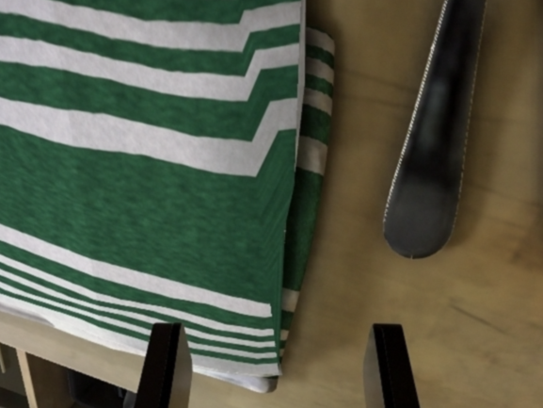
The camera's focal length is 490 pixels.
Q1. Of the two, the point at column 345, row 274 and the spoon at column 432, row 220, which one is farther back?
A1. The point at column 345, row 274.

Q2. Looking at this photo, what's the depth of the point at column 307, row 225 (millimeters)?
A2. 168 millimeters.

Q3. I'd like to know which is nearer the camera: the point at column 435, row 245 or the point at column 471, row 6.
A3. The point at column 471, row 6.

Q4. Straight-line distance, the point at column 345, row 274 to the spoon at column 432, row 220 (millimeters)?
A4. 42 millimeters.

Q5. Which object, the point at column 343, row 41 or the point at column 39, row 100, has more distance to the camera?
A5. The point at column 39, row 100.

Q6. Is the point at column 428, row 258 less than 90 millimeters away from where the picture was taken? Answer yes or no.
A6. No.

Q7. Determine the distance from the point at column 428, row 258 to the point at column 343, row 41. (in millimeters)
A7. 80 millimeters.

